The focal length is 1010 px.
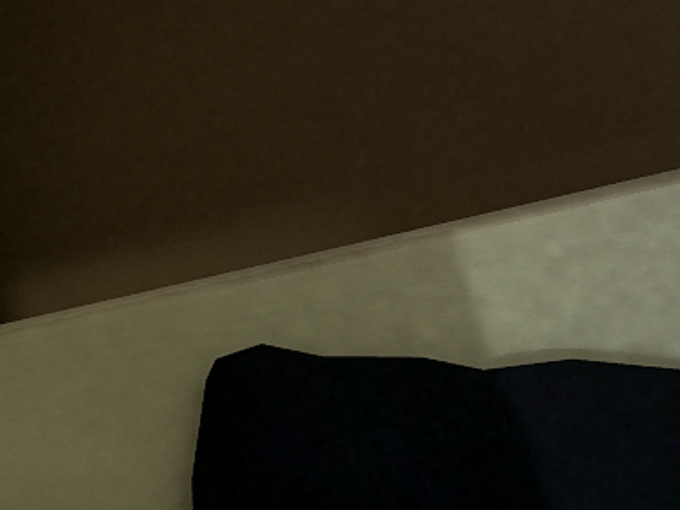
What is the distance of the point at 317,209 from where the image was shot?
3.683ft

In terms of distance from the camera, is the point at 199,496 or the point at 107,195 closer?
the point at 199,496

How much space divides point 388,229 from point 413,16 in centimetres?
32.2

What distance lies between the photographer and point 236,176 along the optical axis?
114.8 cm

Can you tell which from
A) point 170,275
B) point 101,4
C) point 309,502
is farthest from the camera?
point 101,4

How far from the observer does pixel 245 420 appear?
0.155 meters

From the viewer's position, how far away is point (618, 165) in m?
1.151

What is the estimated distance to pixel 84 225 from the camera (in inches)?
43.87

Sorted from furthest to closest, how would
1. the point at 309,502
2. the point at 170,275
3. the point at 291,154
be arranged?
the point at 291,154, the point at 170,275, the point at 309,502

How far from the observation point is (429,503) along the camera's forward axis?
0.148 meters

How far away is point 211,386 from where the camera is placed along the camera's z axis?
0.159 m

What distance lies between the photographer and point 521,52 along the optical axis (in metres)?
1.243

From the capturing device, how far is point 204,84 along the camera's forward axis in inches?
48.09

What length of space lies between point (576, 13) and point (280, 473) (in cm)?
121.4

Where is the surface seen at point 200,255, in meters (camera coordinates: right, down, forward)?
(-0.151, 0.001, 1.092)

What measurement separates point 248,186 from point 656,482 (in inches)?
39.69

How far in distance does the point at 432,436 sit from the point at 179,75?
1.123m

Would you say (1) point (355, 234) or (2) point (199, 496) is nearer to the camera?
(2) point (199, 496)

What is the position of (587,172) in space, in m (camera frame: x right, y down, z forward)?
(0.278, -0.093, 1.146)

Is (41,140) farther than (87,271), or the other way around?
(41,140)

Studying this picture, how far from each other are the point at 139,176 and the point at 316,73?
25.2 centimetres

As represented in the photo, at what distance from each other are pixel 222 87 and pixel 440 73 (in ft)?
0.867

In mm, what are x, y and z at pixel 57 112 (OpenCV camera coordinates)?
(-338, -171, 1200)
